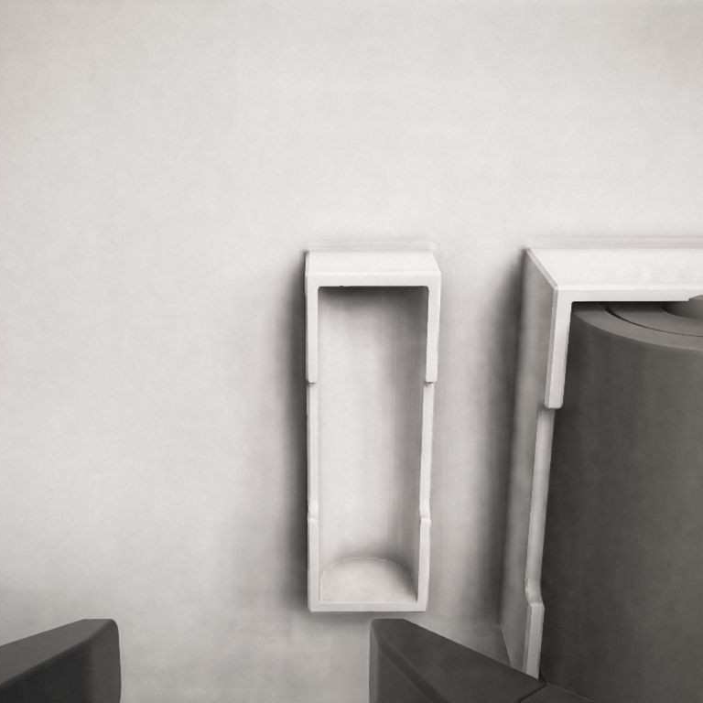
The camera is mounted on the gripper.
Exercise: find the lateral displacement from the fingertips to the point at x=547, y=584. Approximately 4 centimeters right.
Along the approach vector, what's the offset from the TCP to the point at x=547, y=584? The point at x=547, y=584 is 3 centimeters ahead.
